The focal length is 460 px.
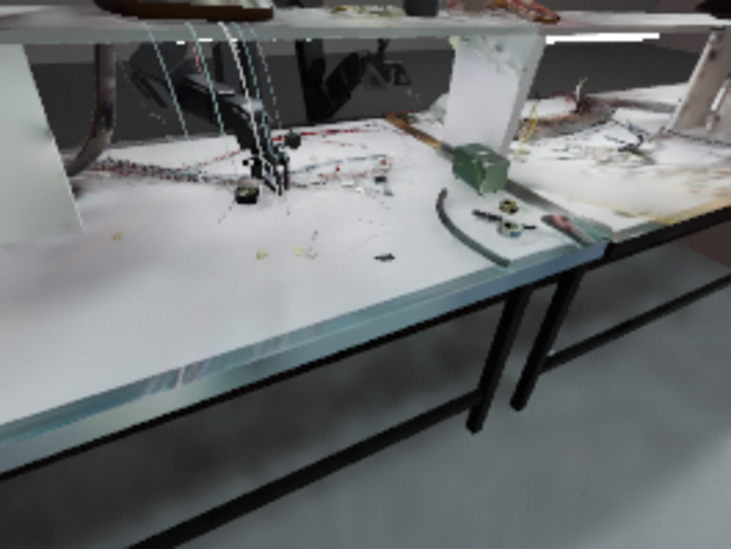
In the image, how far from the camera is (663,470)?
1.388 metres

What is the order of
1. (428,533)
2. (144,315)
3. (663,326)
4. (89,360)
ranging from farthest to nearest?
1. (663,326)
2. (428,533)
3. (144,315)
4. (89,360)

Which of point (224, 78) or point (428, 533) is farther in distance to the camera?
point (224, 78)

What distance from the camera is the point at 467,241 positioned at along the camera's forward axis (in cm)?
95.4

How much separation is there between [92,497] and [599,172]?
1.714 m

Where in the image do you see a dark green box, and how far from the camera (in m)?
(478, 175), 1.166 m

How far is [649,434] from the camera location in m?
1.502

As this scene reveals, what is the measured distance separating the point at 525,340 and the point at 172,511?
4.637 ft

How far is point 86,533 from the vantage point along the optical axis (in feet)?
3.688

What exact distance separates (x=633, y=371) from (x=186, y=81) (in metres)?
1.798

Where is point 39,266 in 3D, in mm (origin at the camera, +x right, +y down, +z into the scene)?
(-576, -9, 813)

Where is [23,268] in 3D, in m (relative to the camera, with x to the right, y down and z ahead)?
(-0.598, -0.004, 0.803)

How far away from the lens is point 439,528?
1191mm

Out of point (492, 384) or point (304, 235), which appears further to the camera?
point (492, 384)

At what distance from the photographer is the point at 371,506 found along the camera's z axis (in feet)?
4.042

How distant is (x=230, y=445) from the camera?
4.485 feet

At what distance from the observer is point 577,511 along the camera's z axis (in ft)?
4.119

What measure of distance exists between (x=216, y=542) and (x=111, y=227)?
0.821 meters
